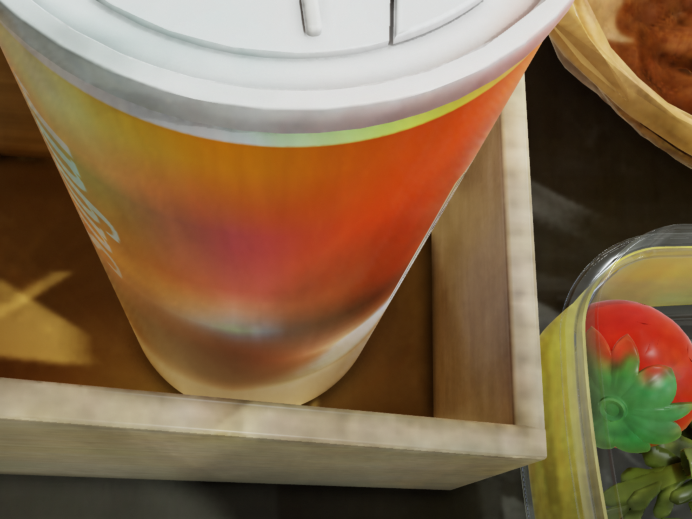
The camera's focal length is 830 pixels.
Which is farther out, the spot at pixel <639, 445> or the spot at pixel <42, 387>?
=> The spot at pixel <639, 445>.
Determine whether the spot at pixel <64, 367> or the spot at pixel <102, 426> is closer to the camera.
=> The spot at pixel <102, 426>.
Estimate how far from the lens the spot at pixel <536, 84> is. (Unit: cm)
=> 30.8 centimetres.
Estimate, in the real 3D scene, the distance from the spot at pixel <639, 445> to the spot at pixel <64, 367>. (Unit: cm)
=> 16.6 centimetres.
